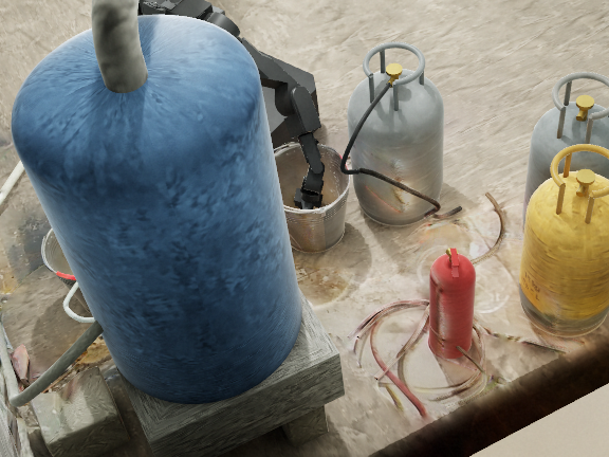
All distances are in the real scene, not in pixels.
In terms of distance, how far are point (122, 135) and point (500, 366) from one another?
1.72 m

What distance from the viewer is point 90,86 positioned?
7.630 feet

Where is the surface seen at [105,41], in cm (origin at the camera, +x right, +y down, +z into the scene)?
(-44.1, -41.3, 221.0)

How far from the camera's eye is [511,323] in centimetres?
349.7

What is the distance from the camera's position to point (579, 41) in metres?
4.37

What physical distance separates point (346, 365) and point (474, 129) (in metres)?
1.22

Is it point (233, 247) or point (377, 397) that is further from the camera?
point (377, 397)

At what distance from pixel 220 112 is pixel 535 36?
8.299 ft

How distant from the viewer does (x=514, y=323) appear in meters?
3.50

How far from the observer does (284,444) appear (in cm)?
329.5

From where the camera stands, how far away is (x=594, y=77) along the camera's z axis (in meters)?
3.26

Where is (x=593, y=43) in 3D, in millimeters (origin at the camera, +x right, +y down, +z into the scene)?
(1243, -794, 4357)

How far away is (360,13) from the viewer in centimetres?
464.5

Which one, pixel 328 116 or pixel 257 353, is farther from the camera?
pixel 328 116

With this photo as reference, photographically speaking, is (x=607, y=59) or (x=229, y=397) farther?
(x=607, y=59)

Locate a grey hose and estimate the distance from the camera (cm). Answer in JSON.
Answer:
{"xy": [10, 379], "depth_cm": 338.2}

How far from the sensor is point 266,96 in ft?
13.08

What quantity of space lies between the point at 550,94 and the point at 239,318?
6.842 feet

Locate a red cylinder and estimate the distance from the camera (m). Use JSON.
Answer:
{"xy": [446, 328], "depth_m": 3.296}

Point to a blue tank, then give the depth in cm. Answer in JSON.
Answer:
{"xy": [136, 242], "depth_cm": 234.0}
